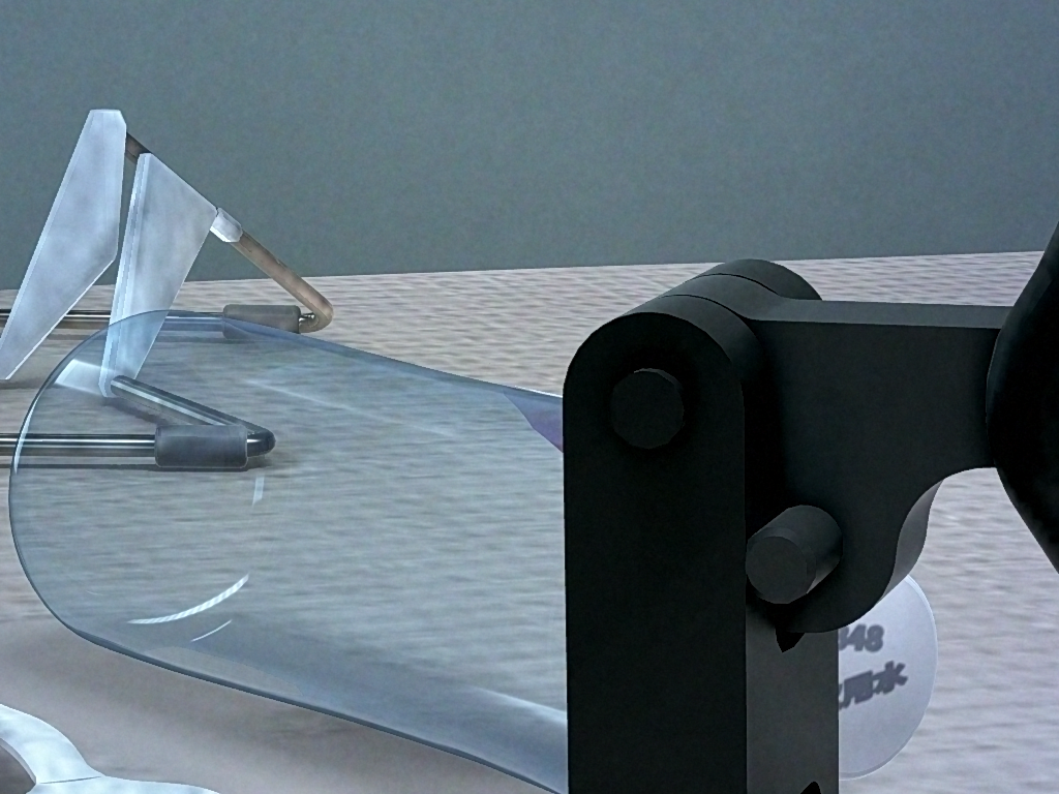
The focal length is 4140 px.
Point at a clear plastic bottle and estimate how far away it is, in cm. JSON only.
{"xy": [451, 605], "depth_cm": 58.9}
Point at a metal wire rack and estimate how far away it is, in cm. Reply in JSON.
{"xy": [67, 237], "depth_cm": 93.1}
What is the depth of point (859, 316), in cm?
26.7
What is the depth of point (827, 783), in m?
0.28
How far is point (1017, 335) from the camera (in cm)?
25.7
